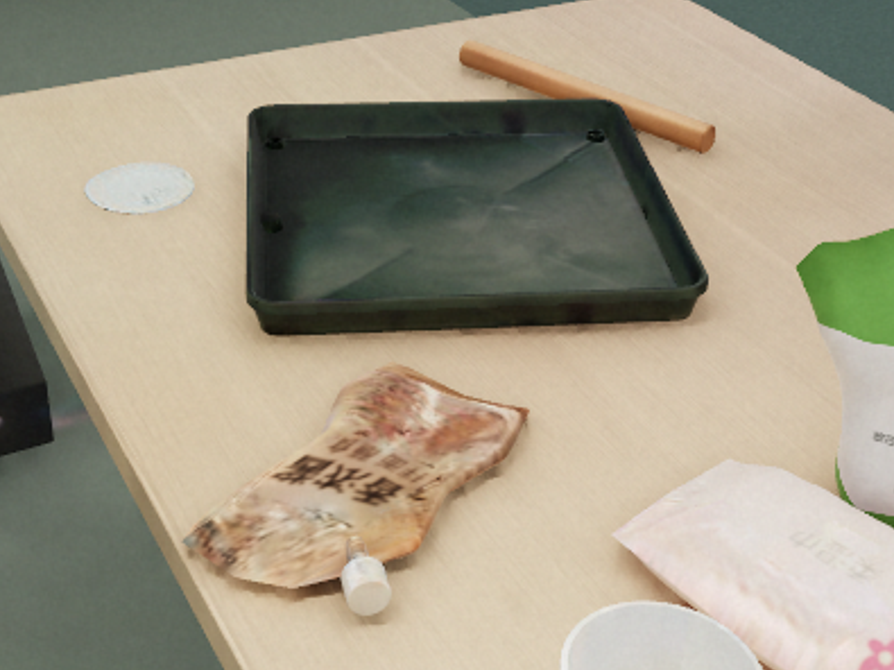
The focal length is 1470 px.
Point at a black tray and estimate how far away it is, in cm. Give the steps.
Position in the image: (331, 250)
Edges: (246, 221), (673, 209)
Apparent size = √((673 - 246)² + (221 - 209)²) = 427 px
Physical size ≈ 28.9 cm
Depth = focal length · physical size / apparent size = 1470 · 28.9 / 427 = 99.5 cm
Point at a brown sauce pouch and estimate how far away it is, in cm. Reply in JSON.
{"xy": [372, 478], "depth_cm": 74.7}
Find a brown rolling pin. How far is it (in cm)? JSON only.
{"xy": [662, 118], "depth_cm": 114.0}
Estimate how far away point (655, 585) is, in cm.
71.6
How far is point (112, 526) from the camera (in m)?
1.811
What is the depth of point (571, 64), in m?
1.278
